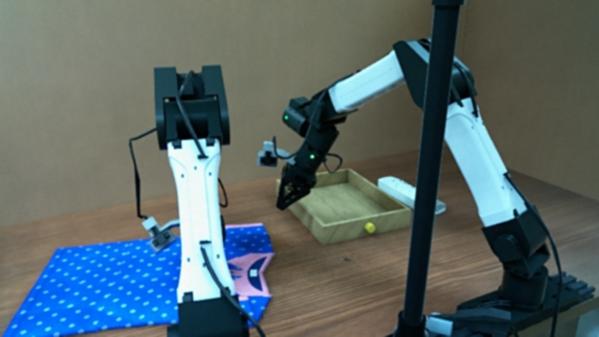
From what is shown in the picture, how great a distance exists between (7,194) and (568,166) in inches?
54.50

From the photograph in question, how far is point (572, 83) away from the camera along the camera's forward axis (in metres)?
1.19

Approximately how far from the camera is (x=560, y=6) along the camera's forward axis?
3.897 ft

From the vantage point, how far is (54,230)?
1.06m

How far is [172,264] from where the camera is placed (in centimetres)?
91.1

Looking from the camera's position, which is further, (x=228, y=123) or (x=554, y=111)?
(x=554, y=111)

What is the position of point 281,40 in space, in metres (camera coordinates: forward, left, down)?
(1.253, 0.049, -0.342)

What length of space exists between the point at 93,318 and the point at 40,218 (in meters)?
0.47

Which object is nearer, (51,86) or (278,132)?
(51,86)

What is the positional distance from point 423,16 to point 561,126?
512 millimetres

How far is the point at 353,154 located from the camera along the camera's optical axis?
147.6 cm

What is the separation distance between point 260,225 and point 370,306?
0.36 meters

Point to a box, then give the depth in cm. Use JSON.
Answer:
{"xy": [335, 201], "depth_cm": 118.7}

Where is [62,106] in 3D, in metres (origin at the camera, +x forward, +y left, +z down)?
(1.063, 0.537, -0.140)

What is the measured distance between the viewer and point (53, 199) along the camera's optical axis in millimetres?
1114

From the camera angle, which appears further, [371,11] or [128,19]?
[371,11]

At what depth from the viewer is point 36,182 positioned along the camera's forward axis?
108.7cm

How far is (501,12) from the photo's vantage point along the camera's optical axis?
4.411 feet
